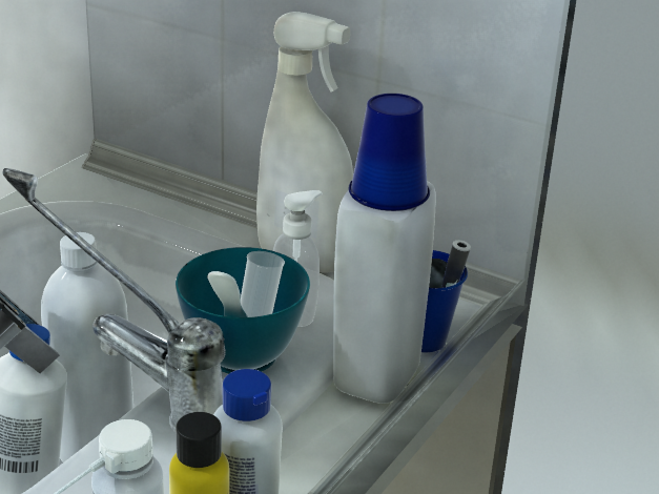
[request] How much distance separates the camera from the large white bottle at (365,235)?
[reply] Estimated at 102.9 cm.
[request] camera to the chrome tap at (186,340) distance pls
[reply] Estimated at 99.7 cm.
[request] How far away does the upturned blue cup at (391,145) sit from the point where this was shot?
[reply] 99.9 cm.
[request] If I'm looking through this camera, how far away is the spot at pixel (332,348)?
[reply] The depth is 116.4 cm.
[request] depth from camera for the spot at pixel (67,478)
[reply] Estimated at 98.8 cm.
